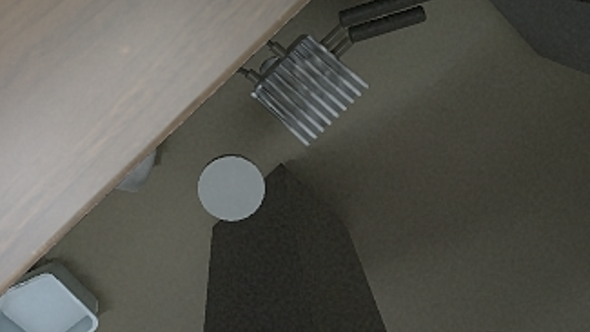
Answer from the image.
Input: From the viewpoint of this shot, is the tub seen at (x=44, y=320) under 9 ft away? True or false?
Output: True.
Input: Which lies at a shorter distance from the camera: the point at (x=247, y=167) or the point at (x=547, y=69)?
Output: The point at (x=247, y=167).
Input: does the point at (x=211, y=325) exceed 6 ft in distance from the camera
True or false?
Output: False.
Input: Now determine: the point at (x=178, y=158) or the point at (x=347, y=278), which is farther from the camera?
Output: The point at (x=178, y=158).
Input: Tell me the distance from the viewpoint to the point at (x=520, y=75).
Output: Approx. 4.1 ft.
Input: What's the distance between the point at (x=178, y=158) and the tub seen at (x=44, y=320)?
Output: Approx. 1.1 ft.
